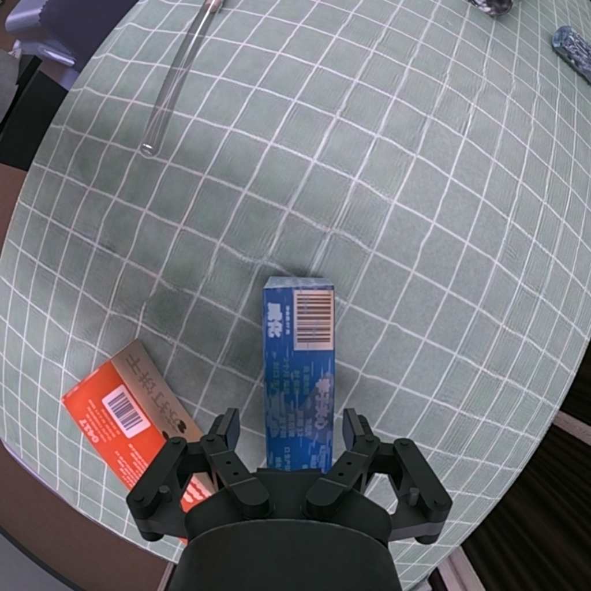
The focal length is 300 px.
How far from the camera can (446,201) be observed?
22.6 cm

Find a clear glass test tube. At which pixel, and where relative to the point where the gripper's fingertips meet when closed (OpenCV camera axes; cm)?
(175, 80), offset (-10.2, -27.5, 0.6)

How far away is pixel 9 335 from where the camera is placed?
239 millimetres

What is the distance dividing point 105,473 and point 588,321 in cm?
61.3

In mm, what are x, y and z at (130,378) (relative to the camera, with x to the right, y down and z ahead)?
(-132, 66, 206)

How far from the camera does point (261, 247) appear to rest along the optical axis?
0.229m

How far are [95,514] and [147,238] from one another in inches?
15.07

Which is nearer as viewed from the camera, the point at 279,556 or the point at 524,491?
the point at 279,556

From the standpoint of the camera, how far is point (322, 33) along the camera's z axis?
210 mm

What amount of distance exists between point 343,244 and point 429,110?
156 mm

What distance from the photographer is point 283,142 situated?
22.2 cm

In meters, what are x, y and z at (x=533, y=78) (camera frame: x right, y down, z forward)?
(0.292, -0.266, 0.208)

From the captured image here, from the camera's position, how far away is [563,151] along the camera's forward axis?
0.219m

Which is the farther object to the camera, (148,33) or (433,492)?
(148,33)

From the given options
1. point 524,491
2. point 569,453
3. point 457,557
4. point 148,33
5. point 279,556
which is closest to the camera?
point 279,556

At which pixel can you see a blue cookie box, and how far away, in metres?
(295, 329), 0.183 metres

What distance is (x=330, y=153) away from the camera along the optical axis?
223 millimetres

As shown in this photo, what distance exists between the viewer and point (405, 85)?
21.4 centimetres

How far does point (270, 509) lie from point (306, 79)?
0.994 feet
